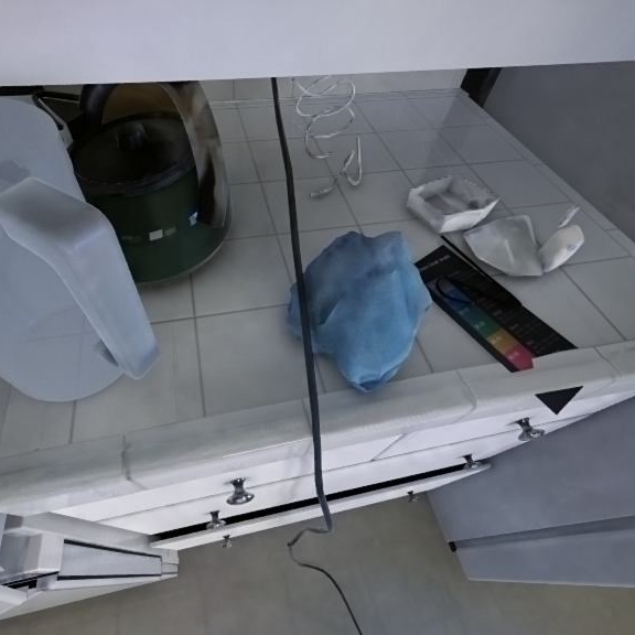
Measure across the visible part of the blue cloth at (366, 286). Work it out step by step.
True size ≈ 13.8 cm
Edges: (360, 232), (379, 386)
Apparent size = √((379 - 360)² + (386 - 232)²) = 155 px
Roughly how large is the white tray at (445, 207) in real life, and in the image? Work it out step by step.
True size ≈ 10.3 cm
Edges: (414, 188), (481, 220)
Apparent size = √((481 - 414)² + (220 - 188)²) = 74 px
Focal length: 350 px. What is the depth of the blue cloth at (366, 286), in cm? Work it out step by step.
Depth = focal length × true size / apparent size = 350 × 13.8 / 155 = 31.2 cm
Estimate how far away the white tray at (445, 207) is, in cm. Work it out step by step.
Depth = focal length × true size / apparent size = 350 × 10.3 / 74 = 48.7 cm
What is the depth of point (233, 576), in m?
0.98
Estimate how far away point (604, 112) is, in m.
0.49
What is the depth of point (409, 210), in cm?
48.2
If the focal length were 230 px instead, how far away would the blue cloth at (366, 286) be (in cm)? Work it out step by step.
Depth = focal length × true size / apparent size = 230 × 13.8 / 155 = 20.5 cm
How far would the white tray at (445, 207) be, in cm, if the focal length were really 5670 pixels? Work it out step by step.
Depth = focal length × true size / apparent size = 5670 × 10.3 / 74 = 789.2 cm
